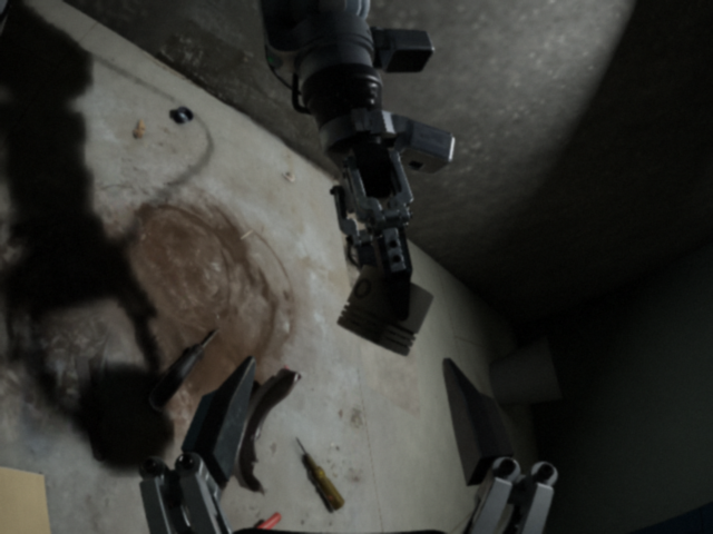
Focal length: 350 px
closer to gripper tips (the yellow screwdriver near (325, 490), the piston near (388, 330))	the piston
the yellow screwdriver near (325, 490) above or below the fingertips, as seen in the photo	below
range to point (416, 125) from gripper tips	188 millimetres
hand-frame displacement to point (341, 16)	left by 9 millimetres, up by 185 millimetres and forward by 179 millimetres
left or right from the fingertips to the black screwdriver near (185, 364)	left
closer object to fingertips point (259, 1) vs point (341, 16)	point (341, 16)
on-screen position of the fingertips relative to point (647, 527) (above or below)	above
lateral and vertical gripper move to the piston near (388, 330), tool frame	right by 26 millimetres and down by 41 millimetres
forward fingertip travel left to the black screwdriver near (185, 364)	116 millimetres
